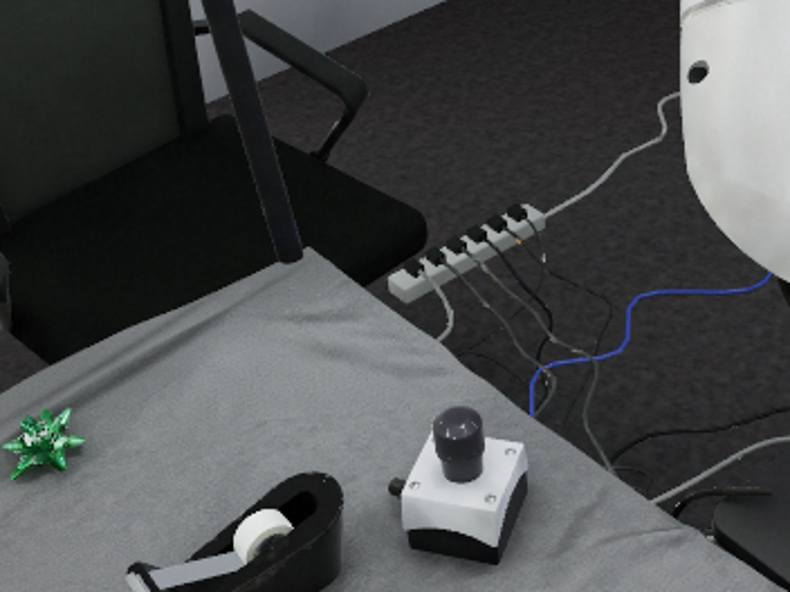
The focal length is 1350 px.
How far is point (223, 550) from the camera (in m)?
0.953
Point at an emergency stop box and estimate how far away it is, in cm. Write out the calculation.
Position in the image: (454, 516)
Opposite edges: (413, 466), (520, 509)
Size in pixels = sqrt((520 - 413)^2 + (509 - 466)^2) = 115 px
Actual size: about 8.8 cm
Distance = focal length * actual size / size in pixels = 1350 * 8.8 / 115 = 103.3 cm
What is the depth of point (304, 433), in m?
1.108
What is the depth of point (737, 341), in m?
2.246
